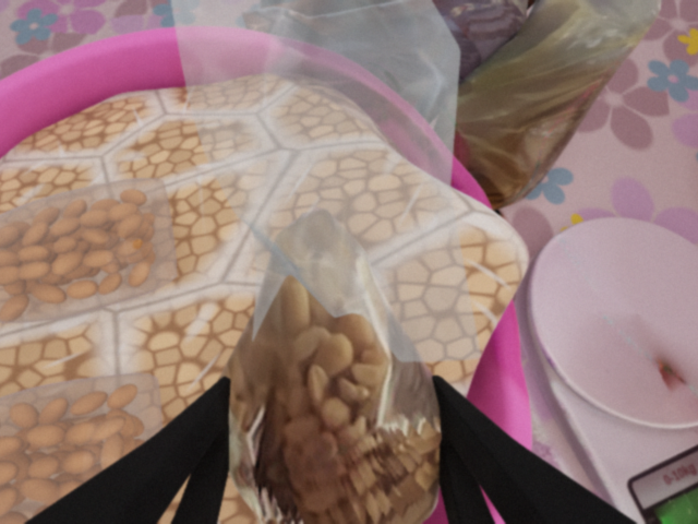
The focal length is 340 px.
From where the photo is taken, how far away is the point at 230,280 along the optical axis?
0.490 feet

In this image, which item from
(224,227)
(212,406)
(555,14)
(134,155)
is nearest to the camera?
(212,406)

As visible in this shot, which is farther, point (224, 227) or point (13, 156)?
point (13, 156)

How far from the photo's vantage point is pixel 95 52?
0.188m

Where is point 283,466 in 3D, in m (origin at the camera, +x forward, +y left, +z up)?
(0.089, 0.018, -0.054)

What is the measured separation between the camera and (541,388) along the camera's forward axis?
0.254 metres

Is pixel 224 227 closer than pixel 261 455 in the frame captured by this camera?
No

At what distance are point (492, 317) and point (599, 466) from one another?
0.567 ft

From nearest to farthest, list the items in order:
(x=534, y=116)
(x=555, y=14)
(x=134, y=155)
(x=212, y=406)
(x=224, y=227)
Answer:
(x=212, y=406)
(x=224, y=227)
(x=134, y=155)
(x=555, y=14)
(x=534, y=116)

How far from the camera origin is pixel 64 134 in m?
0.193

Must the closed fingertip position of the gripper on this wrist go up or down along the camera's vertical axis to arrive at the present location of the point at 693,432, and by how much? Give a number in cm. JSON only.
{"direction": "down", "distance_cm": 6.9}

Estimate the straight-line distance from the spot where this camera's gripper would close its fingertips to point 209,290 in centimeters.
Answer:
7.8

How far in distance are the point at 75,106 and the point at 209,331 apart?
18.0 cm

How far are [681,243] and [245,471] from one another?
12.82 inches

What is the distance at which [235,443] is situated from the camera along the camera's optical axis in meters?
0.094

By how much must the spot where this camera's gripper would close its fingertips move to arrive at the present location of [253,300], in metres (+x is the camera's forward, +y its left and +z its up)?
(0.040, 0.036, 0.023)

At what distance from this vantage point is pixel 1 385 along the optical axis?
0.138 metres

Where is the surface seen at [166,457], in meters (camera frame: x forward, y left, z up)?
(0.062, 0.035, -0.037)

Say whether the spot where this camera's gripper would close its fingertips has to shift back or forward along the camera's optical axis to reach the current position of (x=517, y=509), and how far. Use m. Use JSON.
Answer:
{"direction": "back", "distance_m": 0.047}

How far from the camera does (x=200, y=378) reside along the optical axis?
0.469 feet

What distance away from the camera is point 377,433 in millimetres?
88

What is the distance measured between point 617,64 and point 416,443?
0.878 feet

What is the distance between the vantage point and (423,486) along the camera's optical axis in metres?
0.092

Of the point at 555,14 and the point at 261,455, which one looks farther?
the point at 555,14

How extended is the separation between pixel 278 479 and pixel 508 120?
0.257 metres

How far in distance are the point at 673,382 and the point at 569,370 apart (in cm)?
6.5

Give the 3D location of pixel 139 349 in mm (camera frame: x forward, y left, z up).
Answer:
(147, 96, -40)
